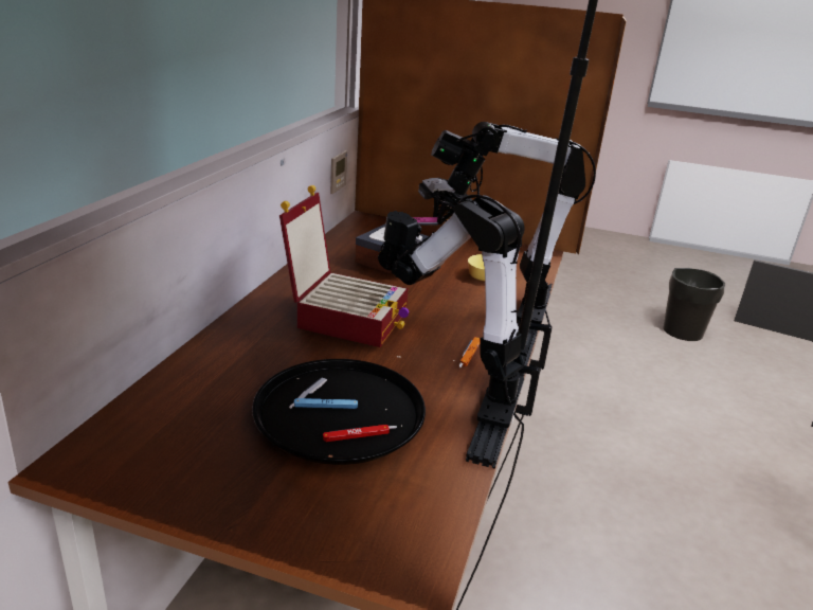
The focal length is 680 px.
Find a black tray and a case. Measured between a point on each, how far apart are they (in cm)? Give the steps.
Black tray: at (404, 399), depth ≈ 150.4 cm
Case: at (376, 303), depth ≈ 175.7 cm
Difference in the image plane ≈ 22.7 cm
Depth difference = 175.7 - 150.4 = 25.3 cm
Distance = √(difference in the image plane² + depth difference²) = √(22.7² + 25.3²) = 34.0 cm
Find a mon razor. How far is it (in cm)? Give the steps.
Position in the image: (353, 433)
Opposite edges: (322, 437), (396, 427)
Size in pixels = √((396 - 322)² + (437 - 427)²) = 75 px
Real size ≈ 15.5 cm
Depth = focal length × real size / size in pixels = 680 × 15.5 / 75 = 140.5 cm
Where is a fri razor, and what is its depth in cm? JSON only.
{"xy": [312, 402], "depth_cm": 144.8}
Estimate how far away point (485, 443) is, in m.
1.38
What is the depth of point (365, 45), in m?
2.34
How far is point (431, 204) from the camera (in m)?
2.49
